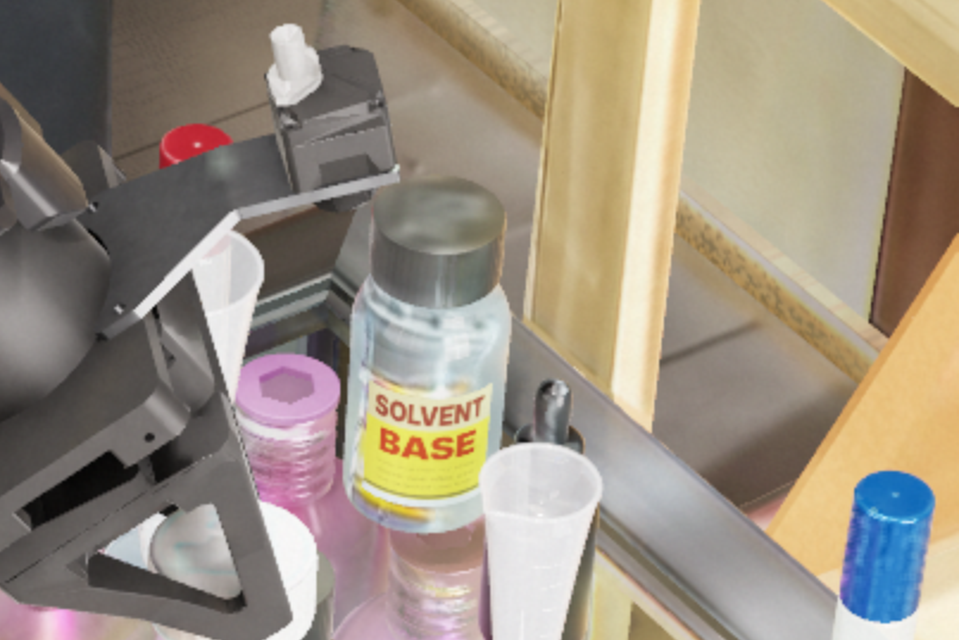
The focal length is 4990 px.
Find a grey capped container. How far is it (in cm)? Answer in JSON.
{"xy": [398, 355], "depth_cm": 158.2}
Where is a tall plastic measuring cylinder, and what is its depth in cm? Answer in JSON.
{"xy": [553, 481], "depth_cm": 149.2}
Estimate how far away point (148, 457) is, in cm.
115.9
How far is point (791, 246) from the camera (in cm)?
316.9
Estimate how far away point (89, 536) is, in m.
1.155
